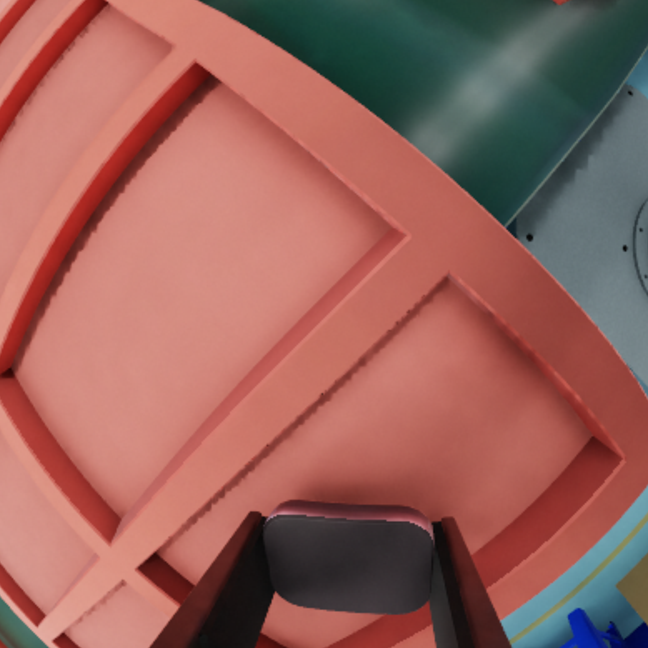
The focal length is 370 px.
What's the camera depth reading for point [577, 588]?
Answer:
I'd say 87.3 cm.
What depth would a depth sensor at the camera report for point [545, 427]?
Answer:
It's roughly 10.8 cm from the lens.
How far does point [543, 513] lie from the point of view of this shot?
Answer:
That's 10.4 cm.
